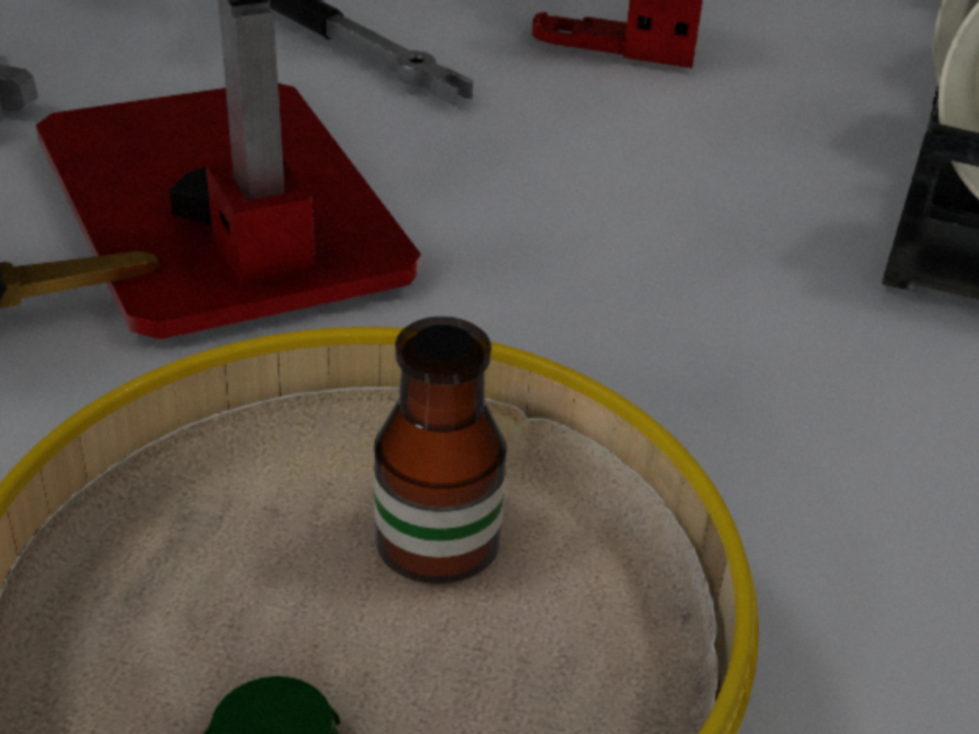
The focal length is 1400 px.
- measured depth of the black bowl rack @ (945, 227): 59.1 centimetres.
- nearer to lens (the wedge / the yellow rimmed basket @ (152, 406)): The yellow rimmed basket.
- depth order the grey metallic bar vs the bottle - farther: The grey metallic bar.
